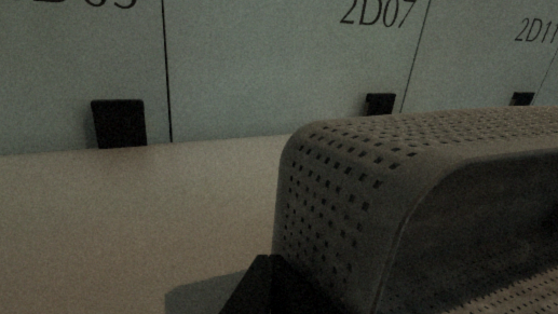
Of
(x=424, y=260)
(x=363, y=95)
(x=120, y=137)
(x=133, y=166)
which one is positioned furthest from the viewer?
(x=363, y=95)

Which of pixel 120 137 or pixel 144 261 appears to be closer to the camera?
pixel 144 261

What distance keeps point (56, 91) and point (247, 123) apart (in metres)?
0.220

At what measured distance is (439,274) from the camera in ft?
0.571

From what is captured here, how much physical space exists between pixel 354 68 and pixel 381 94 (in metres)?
0.064

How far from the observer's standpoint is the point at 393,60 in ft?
1.610

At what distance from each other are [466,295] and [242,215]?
0.139 meters

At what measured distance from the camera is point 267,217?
0.715 ft

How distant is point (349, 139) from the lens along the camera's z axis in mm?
89

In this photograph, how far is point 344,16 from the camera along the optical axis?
42.4cm

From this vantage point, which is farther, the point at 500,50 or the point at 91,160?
the point at 500,50

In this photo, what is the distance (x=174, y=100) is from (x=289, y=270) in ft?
1.000

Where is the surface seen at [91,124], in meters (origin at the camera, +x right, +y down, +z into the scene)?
(-0.210, -0.035, 0.314)

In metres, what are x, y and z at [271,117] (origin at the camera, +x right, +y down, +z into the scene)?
(-0.013, -0.053, 0.420)

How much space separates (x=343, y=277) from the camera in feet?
0.254

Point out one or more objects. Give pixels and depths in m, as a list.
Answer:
- grey basket [495,168]: 0.183 m

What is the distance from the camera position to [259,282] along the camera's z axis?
0.083m

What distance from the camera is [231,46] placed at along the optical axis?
363 millimetres
